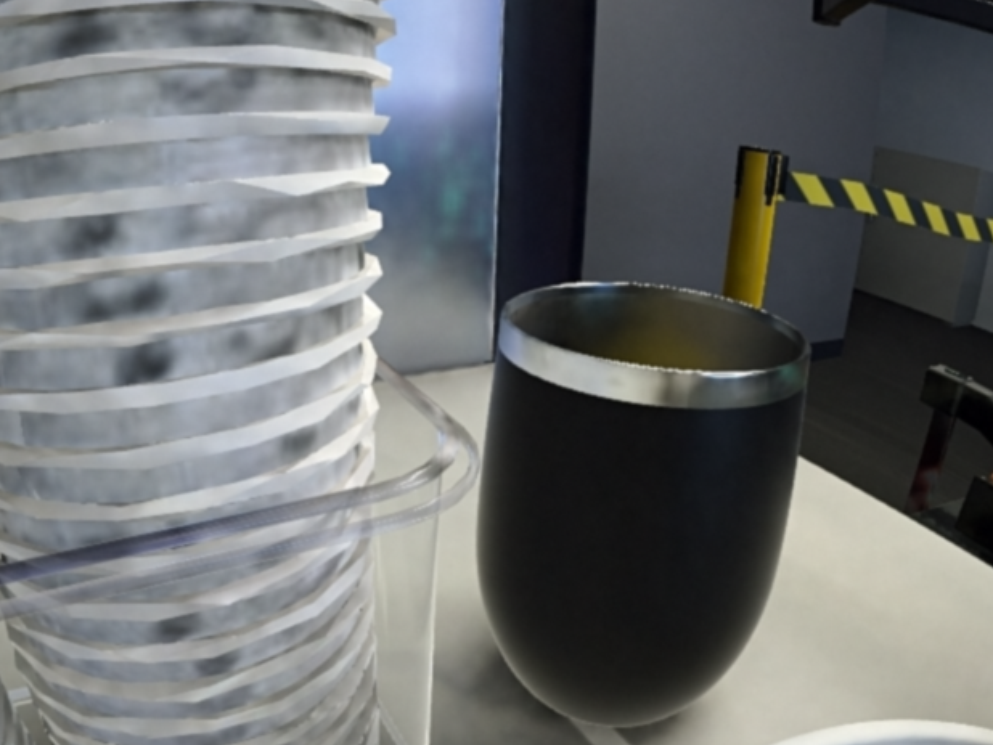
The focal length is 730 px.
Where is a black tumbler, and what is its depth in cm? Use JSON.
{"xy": [584, 543], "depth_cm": 16.2}
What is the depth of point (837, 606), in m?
0.26
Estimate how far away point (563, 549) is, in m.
0.17
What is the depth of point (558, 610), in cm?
17.2
